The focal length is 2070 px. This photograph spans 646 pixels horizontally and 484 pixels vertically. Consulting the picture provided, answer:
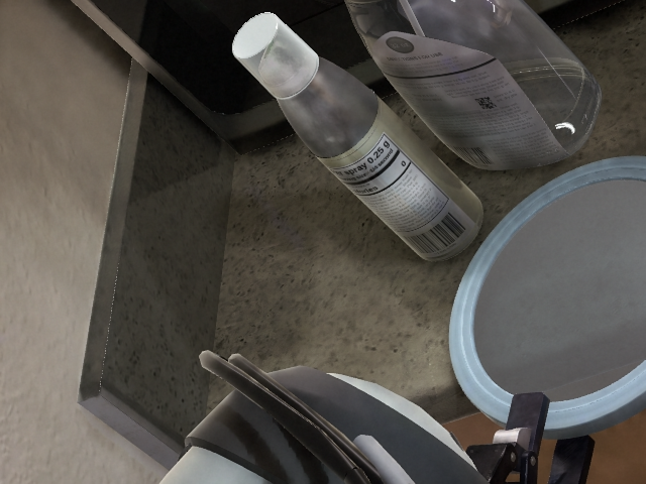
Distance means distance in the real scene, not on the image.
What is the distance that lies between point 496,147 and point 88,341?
0.941 ft

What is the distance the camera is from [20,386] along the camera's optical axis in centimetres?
125.3

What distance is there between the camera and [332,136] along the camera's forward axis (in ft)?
4.03

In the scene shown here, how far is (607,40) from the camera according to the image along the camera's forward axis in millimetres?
1337

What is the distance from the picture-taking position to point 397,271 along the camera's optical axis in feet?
4.38

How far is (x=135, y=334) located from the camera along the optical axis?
1336mm

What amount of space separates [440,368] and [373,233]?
0.460ft

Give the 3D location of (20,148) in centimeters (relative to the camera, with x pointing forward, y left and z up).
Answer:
(133.1, 19.4, 6.0)

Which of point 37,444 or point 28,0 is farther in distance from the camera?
point 28,0

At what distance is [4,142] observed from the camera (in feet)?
4.33

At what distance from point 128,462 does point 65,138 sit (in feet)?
0.73

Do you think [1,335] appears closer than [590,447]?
No

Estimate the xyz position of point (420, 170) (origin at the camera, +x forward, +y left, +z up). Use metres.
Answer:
(1.266, -0.060, 0.043)

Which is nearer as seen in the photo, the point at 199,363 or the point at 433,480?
the point at 433,480

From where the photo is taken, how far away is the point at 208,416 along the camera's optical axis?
2.027 feet

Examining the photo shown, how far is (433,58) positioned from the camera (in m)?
1.24

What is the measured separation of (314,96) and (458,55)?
93 millimetres
